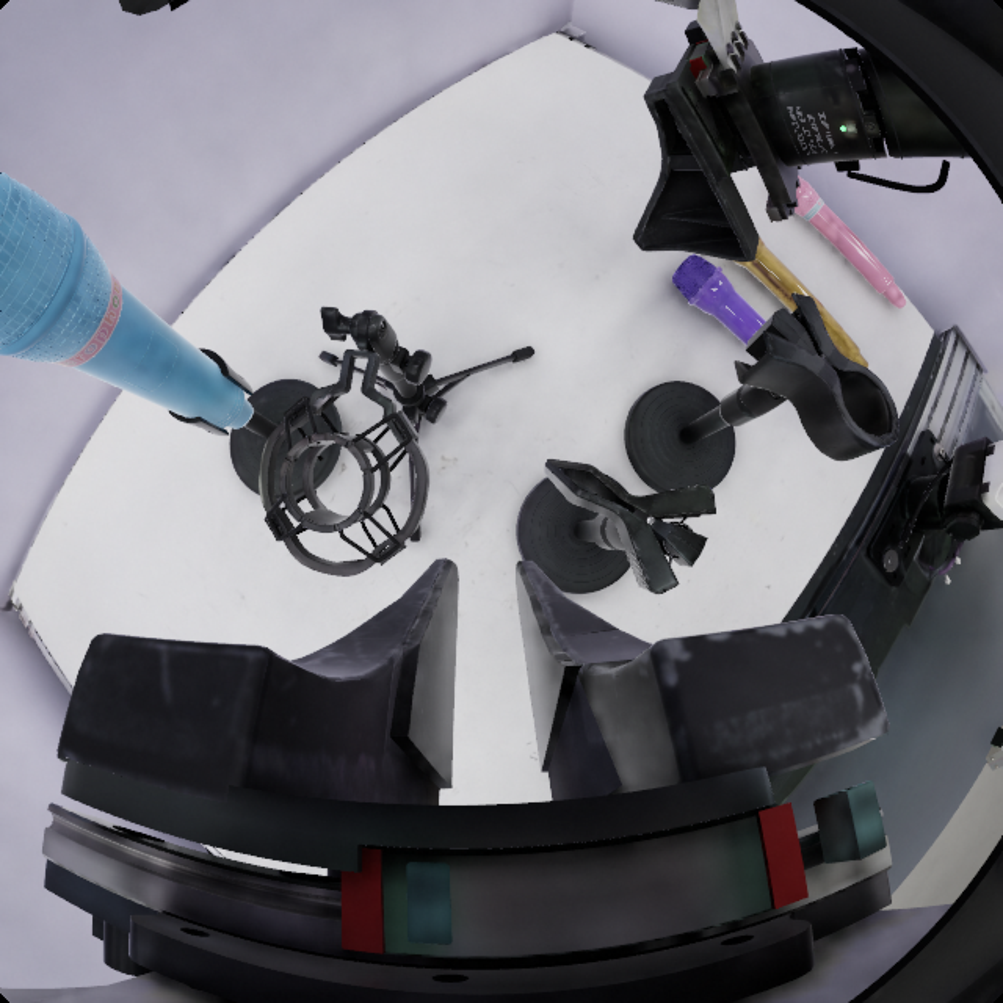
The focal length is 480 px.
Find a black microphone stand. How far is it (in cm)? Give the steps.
Pixel: (412, 372)
Edges: (327, 575), (419, 349)
Apparent span = √((419 - 327)² + (575 - 349)²) = 244 px
Physical span ≈ 13.9 cm
Depth = focal length × physical span / apparent span = 480 × 13.9 / 244 = 27.3 cm
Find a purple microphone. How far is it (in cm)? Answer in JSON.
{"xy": [716, 292], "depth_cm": 40.0}
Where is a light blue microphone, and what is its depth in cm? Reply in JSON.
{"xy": [43, 282], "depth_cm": 7.5}
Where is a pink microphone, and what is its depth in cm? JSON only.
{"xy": [825, 217], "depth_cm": 42.3}
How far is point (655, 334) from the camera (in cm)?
44.1
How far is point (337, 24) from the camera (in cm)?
28.4
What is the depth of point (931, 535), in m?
0.443
